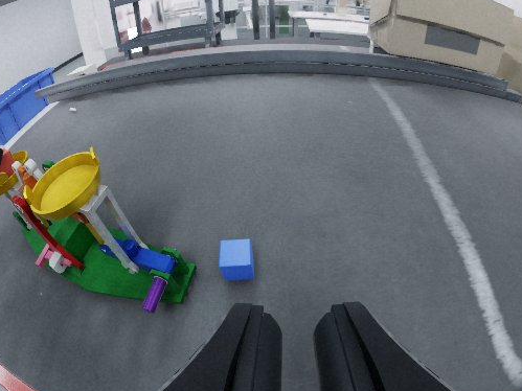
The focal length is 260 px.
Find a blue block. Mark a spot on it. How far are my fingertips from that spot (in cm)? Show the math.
Where the fingertips would meet: pixel (297, 325), depth ≈ 8.5 cm
Blue block: pixel (234, 260), depth ≈ 27.3 cm
Ahead = object depth − fingertip depth = 27.3 − 8.5 = 18.8 cm
Right of the fingertips ≈ -5.9 cm
Down from the fingertips ≈ 3.2 cm
Total distance = √(ahead² + right² + down²) = √(18.8² + (-5.9)² + 3.2²) = 20.0 cm
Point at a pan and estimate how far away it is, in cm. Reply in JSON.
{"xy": [60, 197], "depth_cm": 18.9}
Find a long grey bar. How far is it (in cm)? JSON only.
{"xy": [54, 97], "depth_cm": 78.3}
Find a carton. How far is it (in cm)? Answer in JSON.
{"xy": [401, 15], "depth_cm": 63.2}
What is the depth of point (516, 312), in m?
0.229
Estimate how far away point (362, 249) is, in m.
0.327
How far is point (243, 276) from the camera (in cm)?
28.7
